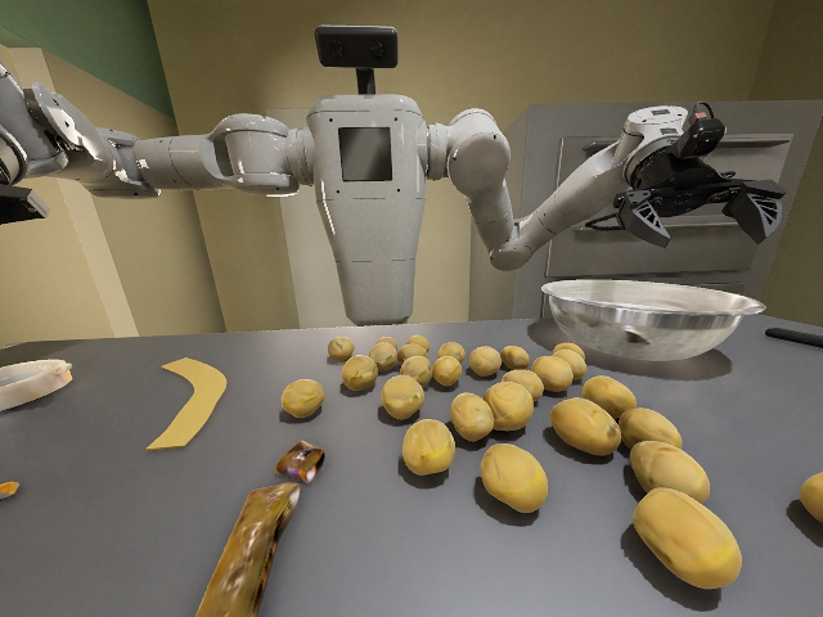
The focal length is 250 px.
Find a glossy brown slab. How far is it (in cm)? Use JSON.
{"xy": [246, 581], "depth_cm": 10.3}
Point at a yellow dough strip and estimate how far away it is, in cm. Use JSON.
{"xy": [194, 413], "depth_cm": 22.4}
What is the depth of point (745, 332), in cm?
36.7
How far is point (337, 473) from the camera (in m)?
0.163
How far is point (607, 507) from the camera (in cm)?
13.8
